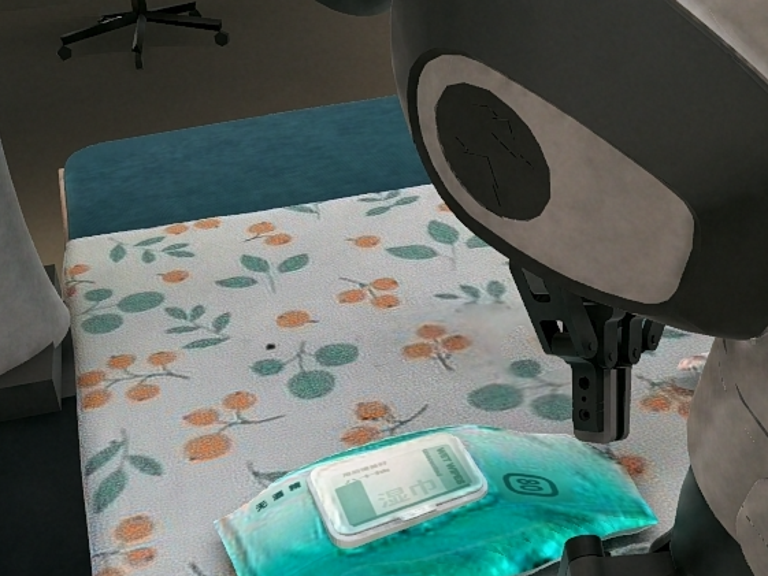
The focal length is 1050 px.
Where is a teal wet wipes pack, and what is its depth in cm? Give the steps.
Position in the image: (423, 500)
Edge pixels: (234, 566), (622, 464)
Size in the image = √((622 − 234)² + (566 − 464)²) = 401 px
Actual size ≈ 22.6 cm
Distance from the camera = focal length × actual size ÷ size in the image = 1050 × 22.6 ÷ 401 = 59.2 cm
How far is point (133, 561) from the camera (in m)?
0.579
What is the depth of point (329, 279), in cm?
84.0
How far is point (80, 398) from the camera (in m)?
0.717
